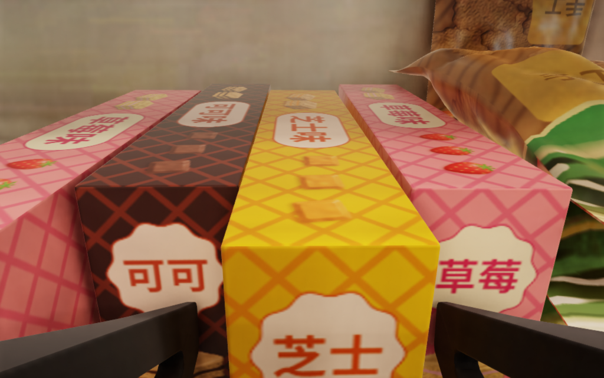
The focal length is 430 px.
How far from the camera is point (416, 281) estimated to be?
0.258 feet

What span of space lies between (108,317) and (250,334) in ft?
0.179

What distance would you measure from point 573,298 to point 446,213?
4.9 centimetres

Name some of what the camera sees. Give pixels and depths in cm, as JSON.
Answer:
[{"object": "yellow wafer box", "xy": [302, 207], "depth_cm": 9.1}]

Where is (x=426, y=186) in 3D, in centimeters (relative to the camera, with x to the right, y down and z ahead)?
(3.0, -0.1, 10.3)

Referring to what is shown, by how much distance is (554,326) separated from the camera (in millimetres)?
73

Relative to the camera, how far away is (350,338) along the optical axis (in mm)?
83

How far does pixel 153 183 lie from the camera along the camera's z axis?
104mm

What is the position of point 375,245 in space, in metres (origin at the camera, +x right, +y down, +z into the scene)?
(0.013, 0.010, 0.076)

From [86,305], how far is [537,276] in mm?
120

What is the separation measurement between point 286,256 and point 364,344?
2.5 cm

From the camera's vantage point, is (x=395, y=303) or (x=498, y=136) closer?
(x=395, y=303)

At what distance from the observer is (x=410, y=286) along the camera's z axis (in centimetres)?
7.9

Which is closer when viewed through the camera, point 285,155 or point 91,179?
point 91,179

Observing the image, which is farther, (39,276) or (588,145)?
(588,145)

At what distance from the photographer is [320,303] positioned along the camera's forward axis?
0.262 feet

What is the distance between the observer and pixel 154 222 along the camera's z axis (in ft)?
0.347

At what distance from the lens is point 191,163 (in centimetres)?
12.0
